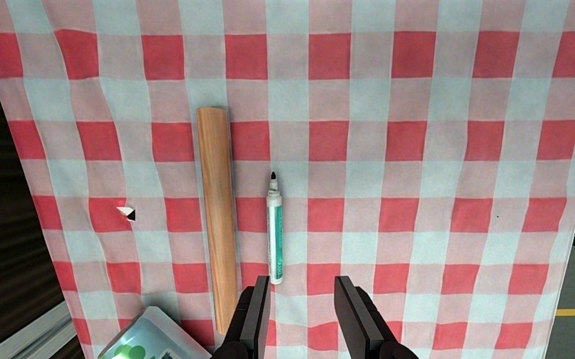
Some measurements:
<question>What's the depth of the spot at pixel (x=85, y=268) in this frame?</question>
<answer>204 mm</answer>
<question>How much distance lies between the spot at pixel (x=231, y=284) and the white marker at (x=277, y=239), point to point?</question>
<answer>71 mm</answer>
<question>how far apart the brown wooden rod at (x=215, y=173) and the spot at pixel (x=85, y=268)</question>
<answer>212 mm</answer>
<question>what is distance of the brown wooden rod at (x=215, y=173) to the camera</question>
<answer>160 mm</answer>
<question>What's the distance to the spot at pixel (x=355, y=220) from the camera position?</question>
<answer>193 mm</answer>
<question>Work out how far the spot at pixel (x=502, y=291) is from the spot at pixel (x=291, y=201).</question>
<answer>282 mm</answer>
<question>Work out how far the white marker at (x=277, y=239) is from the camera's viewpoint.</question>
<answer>182 mm</answer>
